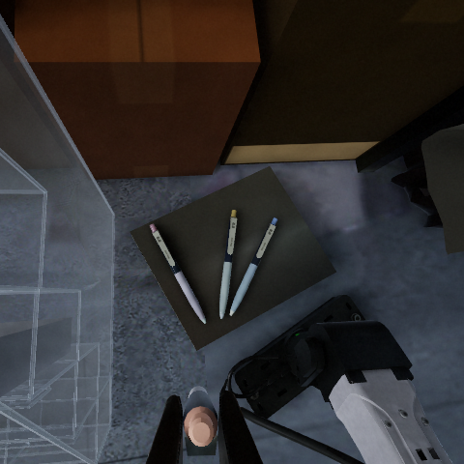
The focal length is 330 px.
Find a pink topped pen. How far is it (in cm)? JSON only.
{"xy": [191, 300], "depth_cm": 41.4}
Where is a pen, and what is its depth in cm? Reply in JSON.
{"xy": [256, 259], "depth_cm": 43.3}
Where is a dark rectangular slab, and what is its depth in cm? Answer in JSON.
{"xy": [193, 231], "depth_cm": 44.2}
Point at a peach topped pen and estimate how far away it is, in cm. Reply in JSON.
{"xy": [203, 441], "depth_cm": 7.7}
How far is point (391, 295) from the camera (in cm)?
49.7
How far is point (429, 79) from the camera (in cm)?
32.7
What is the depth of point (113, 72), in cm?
25.5
